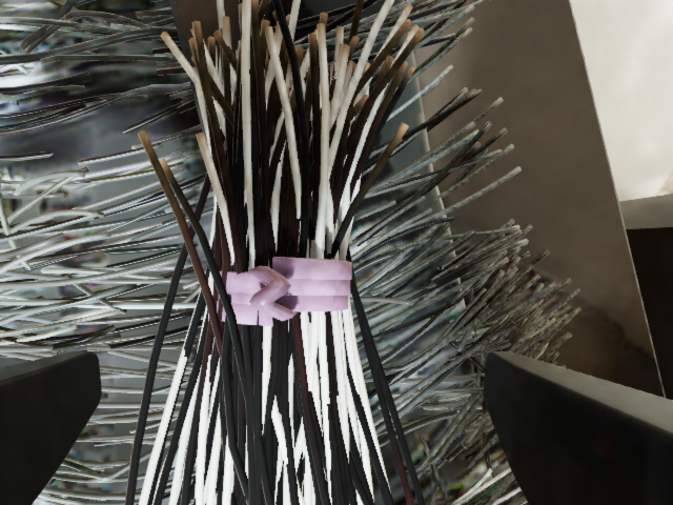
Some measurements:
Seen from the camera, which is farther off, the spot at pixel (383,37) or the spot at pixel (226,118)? The spot at pixel (383,37).
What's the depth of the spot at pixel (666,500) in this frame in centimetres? 4 cm.
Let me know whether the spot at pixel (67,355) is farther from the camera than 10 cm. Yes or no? No.
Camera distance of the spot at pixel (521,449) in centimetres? 7 cm.
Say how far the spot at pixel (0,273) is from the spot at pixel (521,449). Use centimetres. 15 cm.
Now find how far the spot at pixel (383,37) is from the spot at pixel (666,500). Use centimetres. 14 cm.
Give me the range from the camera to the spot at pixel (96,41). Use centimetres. 11 cm.
